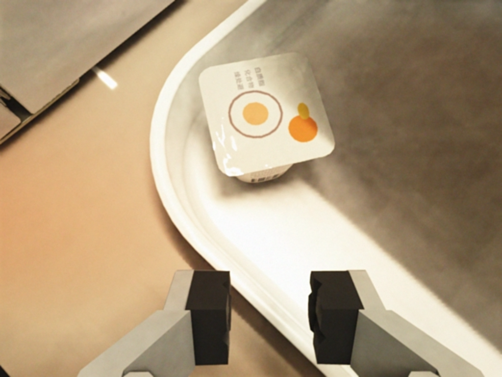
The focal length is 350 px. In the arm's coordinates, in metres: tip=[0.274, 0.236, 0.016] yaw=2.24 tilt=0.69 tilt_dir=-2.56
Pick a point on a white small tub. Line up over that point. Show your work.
White small tub: at (267, 111)
Going straight down, the gripper lands at: (251, 286)
Offset right in the picture ≈ 0.009 m
Offset up in the picture ≈ 0.091 m
Picture right, in the arm's axes = (cos(yaw), sin(yaw)) = (cos(2.24), sin(2.24)) = (-0.620, 0.784)
Picture up, in the arm's axes = (-sin(yaw), cos(yaw)) = (-0.784, -0.620)
Move = offset right × picture right + offset up × picture up = 0.009 × (-0.620, 0.784) + 0.091 × (-0.784, -0.620) = (-0.077, -0.049) m
Goal = tip + move = (0.274, 0.236) + (-0.077, -0.049) = (0.197, 0.187) m
Distance to move = √((-0.077)² + (-0.049)²) = 0.091 m
Lined up already (within 0.02 m)? 0.091 ≥ 0.02, so no
